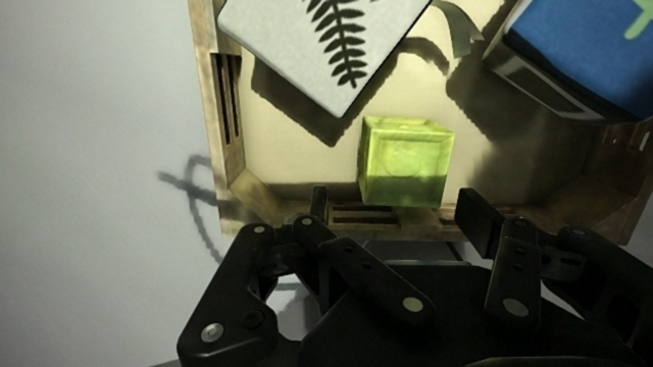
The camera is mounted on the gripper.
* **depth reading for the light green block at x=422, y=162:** 0.19 m
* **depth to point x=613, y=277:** 0.10 m
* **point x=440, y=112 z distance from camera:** 0.23 m
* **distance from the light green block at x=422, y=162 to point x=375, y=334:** 0.14 m
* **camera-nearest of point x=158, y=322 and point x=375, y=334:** point x=375, y=334
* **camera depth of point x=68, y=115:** 0.24 m
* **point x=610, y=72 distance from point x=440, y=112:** 0.10 m
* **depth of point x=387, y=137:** 0.18 m
